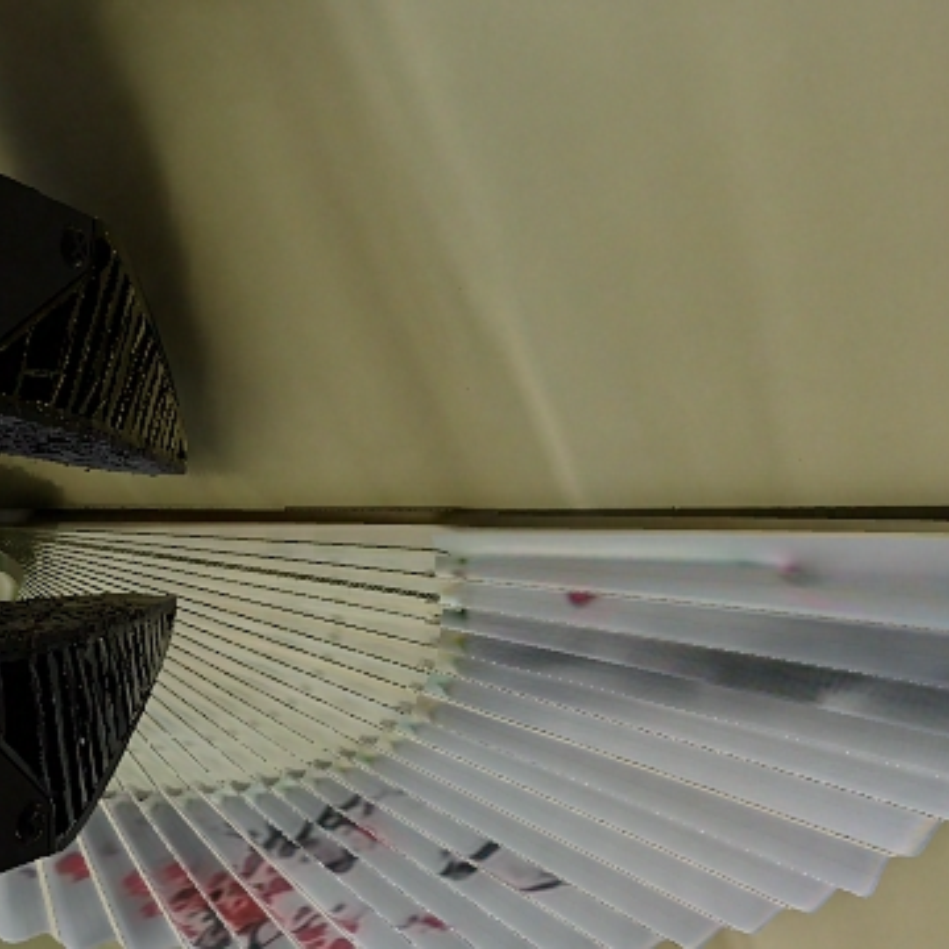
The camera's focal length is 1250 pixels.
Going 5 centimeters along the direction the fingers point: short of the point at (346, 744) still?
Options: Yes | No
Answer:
Yes
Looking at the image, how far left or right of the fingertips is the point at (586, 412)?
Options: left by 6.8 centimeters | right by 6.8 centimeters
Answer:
right by 6.8 centimeters
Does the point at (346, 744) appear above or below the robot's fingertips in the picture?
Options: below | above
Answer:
below
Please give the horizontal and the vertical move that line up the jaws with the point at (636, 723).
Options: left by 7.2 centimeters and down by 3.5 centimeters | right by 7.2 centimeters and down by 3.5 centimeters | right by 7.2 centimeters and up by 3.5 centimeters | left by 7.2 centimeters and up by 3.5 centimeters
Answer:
right by 7.2 centimeters and down by 3.5 centimeters
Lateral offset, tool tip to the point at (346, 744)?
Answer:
right by 0.9 centimeters
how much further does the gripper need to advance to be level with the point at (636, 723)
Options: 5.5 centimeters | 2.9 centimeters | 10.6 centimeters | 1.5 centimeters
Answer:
5.5 centimeters
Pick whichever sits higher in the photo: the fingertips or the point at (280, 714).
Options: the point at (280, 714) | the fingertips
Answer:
the fingertips
